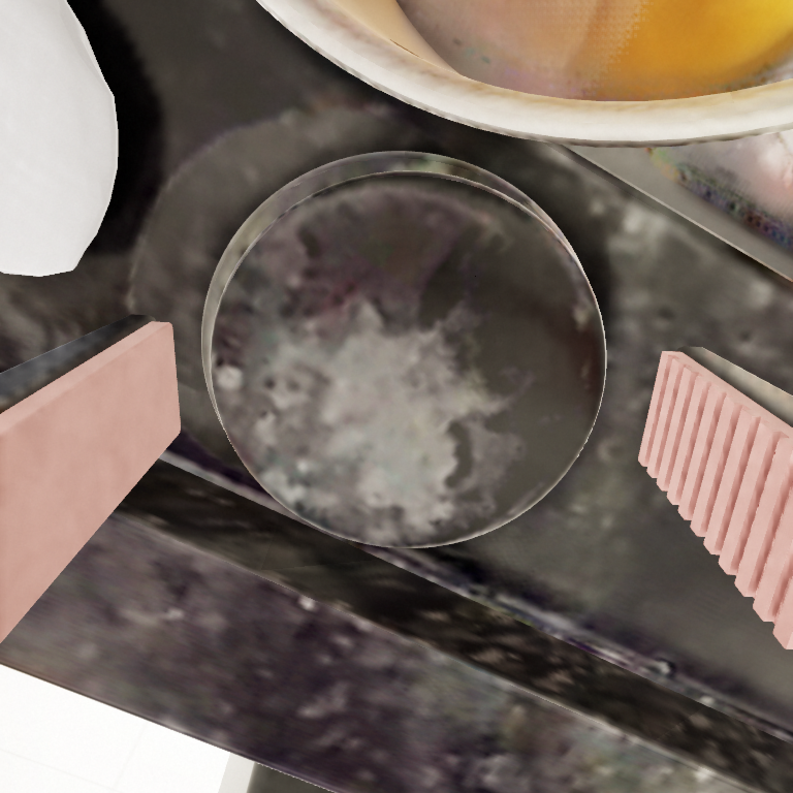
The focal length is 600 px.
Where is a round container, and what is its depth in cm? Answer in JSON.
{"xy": [377, 432], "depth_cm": 10.8}
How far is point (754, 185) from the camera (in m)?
0.246
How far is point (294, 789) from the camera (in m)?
0.484
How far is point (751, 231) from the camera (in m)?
0.248
